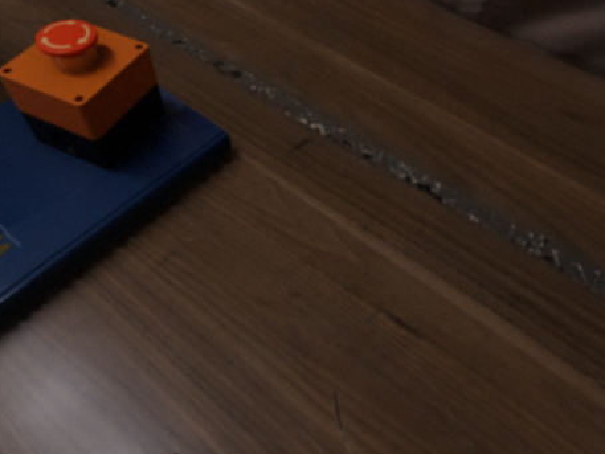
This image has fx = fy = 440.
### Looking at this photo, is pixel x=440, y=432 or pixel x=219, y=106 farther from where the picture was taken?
Pixel x=219, y=106.

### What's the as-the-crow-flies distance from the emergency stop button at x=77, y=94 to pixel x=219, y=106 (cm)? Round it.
15 cm.

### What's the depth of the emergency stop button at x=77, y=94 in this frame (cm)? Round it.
28 cm.

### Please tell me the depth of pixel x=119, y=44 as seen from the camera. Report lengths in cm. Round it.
31 cm.

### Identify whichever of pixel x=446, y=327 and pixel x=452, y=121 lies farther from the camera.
Pixel x=452, y=121.

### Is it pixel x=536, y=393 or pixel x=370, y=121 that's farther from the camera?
Pixel x=370, y=121.

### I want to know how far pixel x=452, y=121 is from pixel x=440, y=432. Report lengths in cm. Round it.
28 cm.

